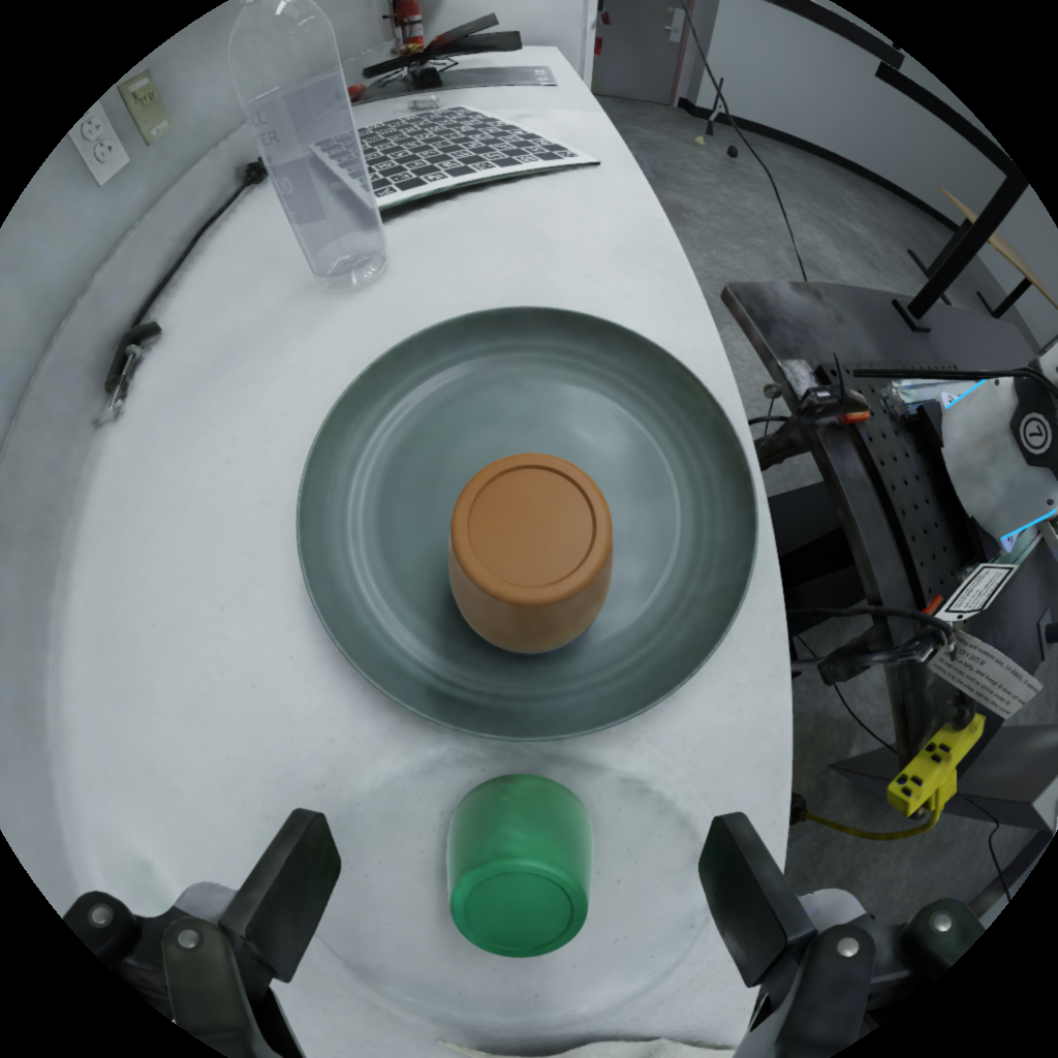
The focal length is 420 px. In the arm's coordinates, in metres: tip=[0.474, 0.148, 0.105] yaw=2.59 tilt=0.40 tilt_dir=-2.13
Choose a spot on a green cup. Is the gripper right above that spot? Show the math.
Green cup: at (539, 847)
Going straight down, the gripper lands at: (523, 736)
Error right in the image ≈ 0.006 m
Error up in the image ≈ -0.033 m
Image right, in the arm's axes = (cos(yaw), sin(yaw)) = (cos(2.59), sin(2.59)) = (-0.852, 0.524)
Image up, in the arm's axes = (-sin(yaw), cos(yaw)) = (-0.524, -0.852)
Move = error right × image right + error up × image up = 0.006 × (-0.852, 0.524) + (-0.033) × (-0.524, -0.852) = (0.012, 0.031) m
Goal = tip + move = (0.474, 0.148) + (0.012, 0.031) = (0.486, 0.179) m
Length of the move = √(0.012² + 0.031²) = 0.033 m
Lined up (within 0.02 m)? 0.033 ≥ 0.02, so no
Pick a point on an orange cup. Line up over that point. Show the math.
Orange cup: at (504, 542)
Going straight down, the gripper lands at: (523, 736)
Error right in the image ≈ -0.006 m
Error up in the image ≈ 0.076 m
Image right, in the arm's axes = (cos(yaw), sin(yaw)) = (cos(2.59), sin(2.59)) = (-0.852, 0.524)
Image up, in the arm's axes = (-sin(yaw), cos(yaw)) = (-0.524, -0.852)
Move = error right × image right + error up × image up = -0.006 × (-0.852, 0.524) + 0.076 × (-0.524, -0.852) = (-0.035, -0.068) m
Goal = tip + move = (0.474, 0.148) + (-0.035, -0.068) = (0.439, 0.080) m
Length of the move = √((-0.035)² + (-0.068)²) = 0.076 m
Lined up already (within 0.02 m)? 0.076 ≥ 0.02, so no
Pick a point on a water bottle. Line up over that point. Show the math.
Water bottle: at (288, 121)
Going straight down, the gripper lands at: (523, 736)
Error right in the image ≈ -0.148 m
Error up in the image ≈ 0.325 m
Image right, in the arm's axes = (cos(yaw), sin(yaw)) = (cos(2.59), sin(2.59)) = (-0.852, 0.524)
Image up, in the arm's axes = (-sin(yaw), cos(yaw)) = (-0.524, -0.852)
Move = error right × image right + error up × image up = -0.148 × (-0.852, 0.524) + 0.325 × (-0.524, -0.852) = (-0.044, -0.354) m
Goal = tip + move = (0.474, 0.148) + (-0.044, -0.354) = (0.430, -0.206) m
Length of the move = √((-0.044)² + (-0.354)²) = 0.357 m
Lined up already (within 0.02 m)? 0.357 ≥ 0.02, so no
